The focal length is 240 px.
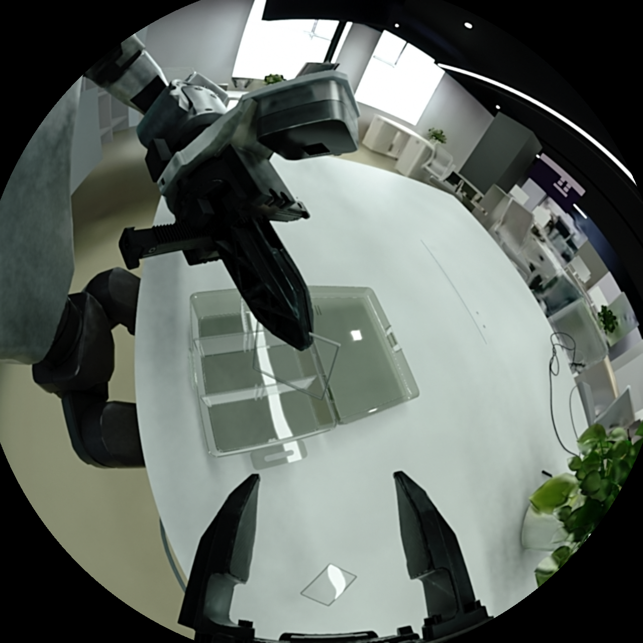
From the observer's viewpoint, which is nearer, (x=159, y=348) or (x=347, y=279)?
(x=159, y=348)

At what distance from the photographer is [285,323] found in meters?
0.122

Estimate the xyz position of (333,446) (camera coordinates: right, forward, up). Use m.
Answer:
(0.013, 0.227, -0.133)

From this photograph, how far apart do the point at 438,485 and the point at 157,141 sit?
1.391ft

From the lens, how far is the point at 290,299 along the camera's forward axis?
0.112 metres

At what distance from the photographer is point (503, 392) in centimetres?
35.1

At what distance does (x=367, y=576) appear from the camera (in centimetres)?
14.7

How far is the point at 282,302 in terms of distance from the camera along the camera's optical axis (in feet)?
0.361

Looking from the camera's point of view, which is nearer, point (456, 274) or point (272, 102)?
point (272, 102)

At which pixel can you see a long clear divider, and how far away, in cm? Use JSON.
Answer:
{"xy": [207, 348], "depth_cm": 22.1}

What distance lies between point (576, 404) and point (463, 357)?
0.739 m

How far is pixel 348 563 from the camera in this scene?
0.155 m

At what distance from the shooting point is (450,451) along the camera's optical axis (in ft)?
0.849

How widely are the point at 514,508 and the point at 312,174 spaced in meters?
0.876

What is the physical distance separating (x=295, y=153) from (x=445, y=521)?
0.181 m

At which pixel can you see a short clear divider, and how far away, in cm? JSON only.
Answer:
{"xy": [334, 582], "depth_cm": 13.6}

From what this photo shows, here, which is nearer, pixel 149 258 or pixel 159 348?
pixel 159 348

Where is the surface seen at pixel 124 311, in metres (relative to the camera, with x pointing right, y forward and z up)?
(-0.317, 0.288, 0.017)

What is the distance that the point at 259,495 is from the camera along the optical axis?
0.586 feet
